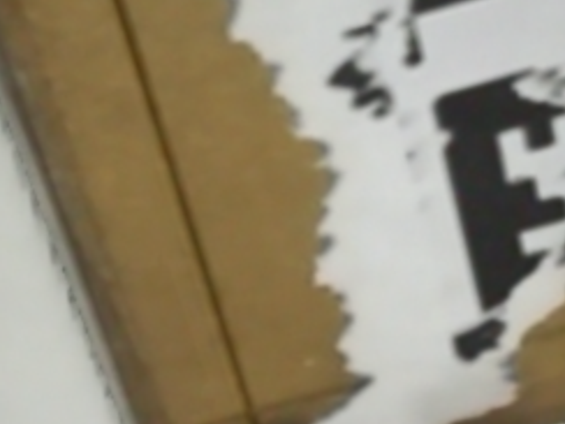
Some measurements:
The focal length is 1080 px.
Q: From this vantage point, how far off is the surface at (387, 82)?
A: Looks like 0.235 meters.
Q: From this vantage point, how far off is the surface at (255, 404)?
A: Looks like 0.260 meters.
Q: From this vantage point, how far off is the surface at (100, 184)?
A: Looks like 0.239 meters.
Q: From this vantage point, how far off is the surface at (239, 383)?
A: Looks like 0.258 meters.
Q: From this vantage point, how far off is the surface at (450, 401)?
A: Looks like 0.263 meters.
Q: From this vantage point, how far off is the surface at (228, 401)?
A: Looks like 0.260 meters.
